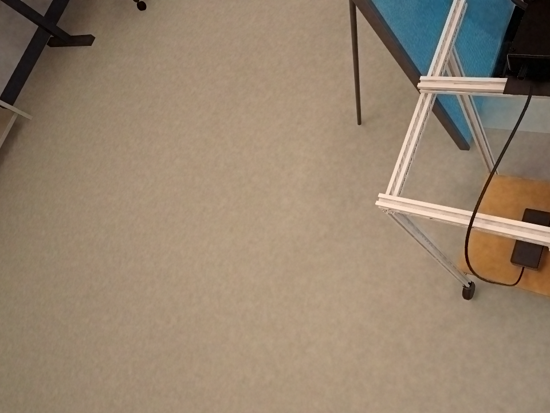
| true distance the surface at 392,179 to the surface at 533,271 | 552 mm |
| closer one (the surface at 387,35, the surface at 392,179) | the surface at 392,179 |
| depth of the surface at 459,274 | 1049 mm |
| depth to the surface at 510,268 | 1000 mm |
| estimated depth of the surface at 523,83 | 579 mm |
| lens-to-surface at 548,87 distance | 558 mm |
